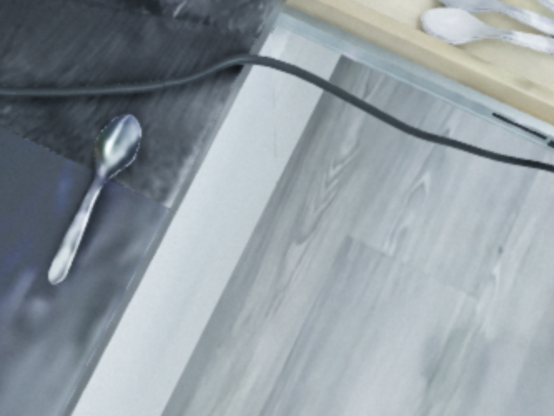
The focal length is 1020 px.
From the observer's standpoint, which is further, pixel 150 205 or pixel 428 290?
pixel 428 290

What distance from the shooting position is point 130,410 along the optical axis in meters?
1.146

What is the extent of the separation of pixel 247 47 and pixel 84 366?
265mm

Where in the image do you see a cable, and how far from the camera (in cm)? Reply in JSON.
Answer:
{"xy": [172, 82], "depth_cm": 76.3}

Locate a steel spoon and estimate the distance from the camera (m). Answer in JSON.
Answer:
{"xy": [118, 130], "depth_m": 0.759}

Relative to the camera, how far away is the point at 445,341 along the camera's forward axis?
5.217 feet

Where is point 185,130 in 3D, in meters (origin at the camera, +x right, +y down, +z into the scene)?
(-0.069, -0.058, 0.764)

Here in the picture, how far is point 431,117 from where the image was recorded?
1.654 meters

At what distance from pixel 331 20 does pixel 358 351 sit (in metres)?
0.800

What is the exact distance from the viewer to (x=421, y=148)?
164.5 cm

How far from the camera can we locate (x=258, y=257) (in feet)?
5.299

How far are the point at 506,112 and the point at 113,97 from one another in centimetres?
34.1

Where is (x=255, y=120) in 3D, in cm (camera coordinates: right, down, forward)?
(-2.2, -8.9, 103.7)

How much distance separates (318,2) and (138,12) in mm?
167

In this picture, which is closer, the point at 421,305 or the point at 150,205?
the point at 150,205

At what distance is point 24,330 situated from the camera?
2.422 ft

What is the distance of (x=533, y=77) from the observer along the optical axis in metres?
0.927

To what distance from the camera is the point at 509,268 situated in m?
1.610
